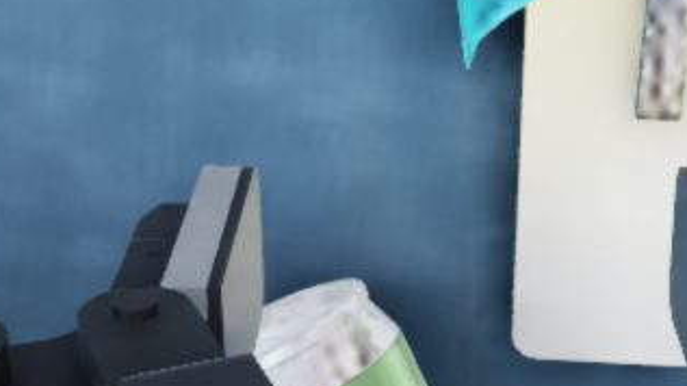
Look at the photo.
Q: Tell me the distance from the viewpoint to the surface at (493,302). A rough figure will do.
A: 13 inches
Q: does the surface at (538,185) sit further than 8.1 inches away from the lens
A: yes
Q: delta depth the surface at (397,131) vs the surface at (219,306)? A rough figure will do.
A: 6 inches
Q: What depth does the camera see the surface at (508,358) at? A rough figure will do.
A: 13 inches
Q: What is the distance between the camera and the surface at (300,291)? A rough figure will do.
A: 12 inches
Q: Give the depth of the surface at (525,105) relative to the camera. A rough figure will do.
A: 12 inches
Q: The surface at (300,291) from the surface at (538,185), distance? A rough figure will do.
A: 2 inches
